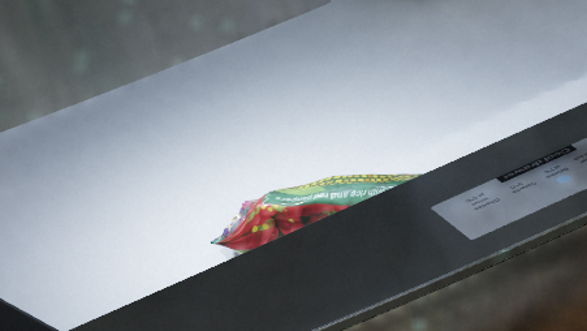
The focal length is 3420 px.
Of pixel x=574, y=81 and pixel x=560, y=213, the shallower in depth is pixel x=560, y=213.
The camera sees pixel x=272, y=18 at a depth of 215 centimeters.
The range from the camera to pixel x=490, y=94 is 238 centimeters.
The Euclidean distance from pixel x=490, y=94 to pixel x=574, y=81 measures 6 centimeters.
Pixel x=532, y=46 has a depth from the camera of 243 centimeters.
